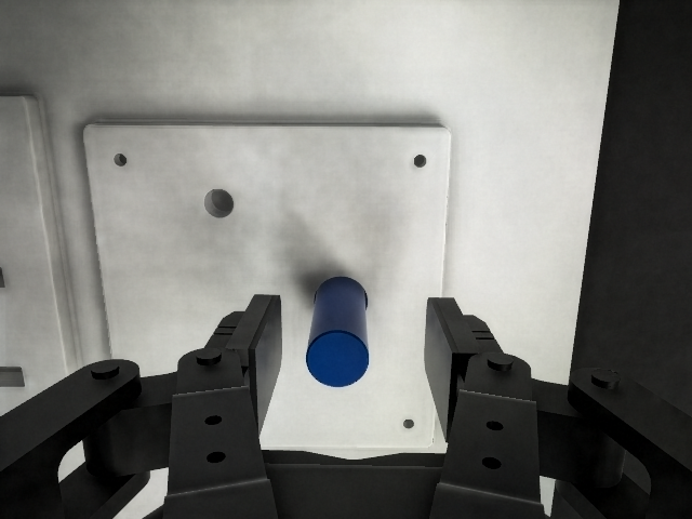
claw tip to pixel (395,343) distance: 3.7 centimetres
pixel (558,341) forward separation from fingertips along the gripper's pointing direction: 3.9 centimetres
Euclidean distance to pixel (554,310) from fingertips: 7.9 centimetres
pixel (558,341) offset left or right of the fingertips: 7.1 centimetres right
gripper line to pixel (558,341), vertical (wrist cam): 1.9 centimetres down
